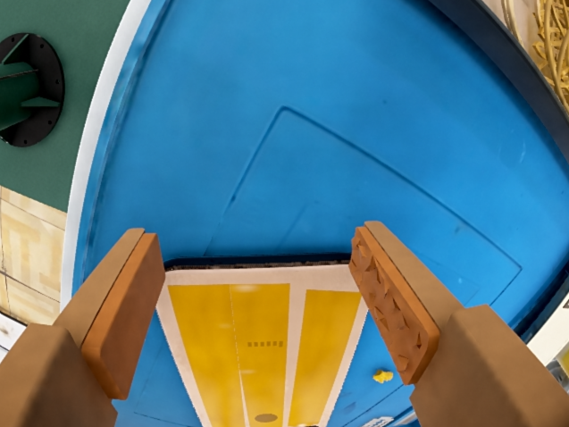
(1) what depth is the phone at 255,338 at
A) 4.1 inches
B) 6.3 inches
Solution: A
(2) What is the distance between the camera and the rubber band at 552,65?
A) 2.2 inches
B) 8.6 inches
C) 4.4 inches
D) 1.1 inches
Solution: A
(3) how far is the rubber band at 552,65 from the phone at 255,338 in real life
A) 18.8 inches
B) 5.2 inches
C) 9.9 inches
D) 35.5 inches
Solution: B
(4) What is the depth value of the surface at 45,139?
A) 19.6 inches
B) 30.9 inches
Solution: A
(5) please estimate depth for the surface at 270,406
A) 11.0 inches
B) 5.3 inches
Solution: B
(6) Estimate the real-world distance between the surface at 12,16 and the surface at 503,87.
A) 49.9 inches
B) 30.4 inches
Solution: B
